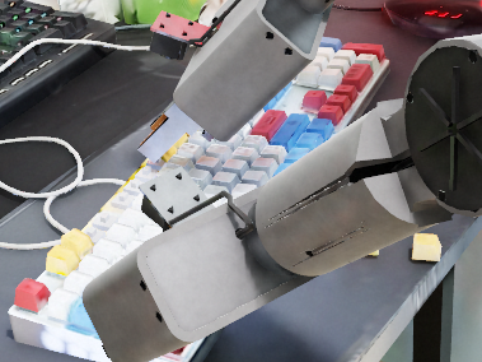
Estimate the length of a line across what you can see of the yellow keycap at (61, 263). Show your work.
Physical size ~ 1.7 cm
Opposite edges: (59, 273), (66, 247)
Size in pixels = sqrt((66 - 59)**2 + (273 - 247)**2) = 27 px
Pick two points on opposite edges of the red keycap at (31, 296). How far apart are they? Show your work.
Physical size ~ 1.8 cm
Opposite edges: (28, 309), (37, 280)
Size in pixels = sqrt((37 - 28)**2 + (309 - 280)**2) = 30 px
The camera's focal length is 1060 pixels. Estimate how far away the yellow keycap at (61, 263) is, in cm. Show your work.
Depth = focal length * physical size / size in pixels = 1060 * 1.7 / 27 = 66.7 cm
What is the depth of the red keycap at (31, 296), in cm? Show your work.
Depth = focal length * physical size / size in pixels = 1060 * 1.8 / 30 = 63.6 cm
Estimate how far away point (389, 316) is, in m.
0.64
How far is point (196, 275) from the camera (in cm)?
44.7
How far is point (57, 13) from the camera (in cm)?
100.8
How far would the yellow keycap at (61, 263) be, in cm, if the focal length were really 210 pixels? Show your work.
Depth = focal length * physical size / size in pixels = 210 * 1.7 / 27 = 13.2 cm
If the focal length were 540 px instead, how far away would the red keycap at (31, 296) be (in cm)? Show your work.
Depth = focal length * physical size / size in pixels = 540 * 1.8 / 30 = 32.4 cm
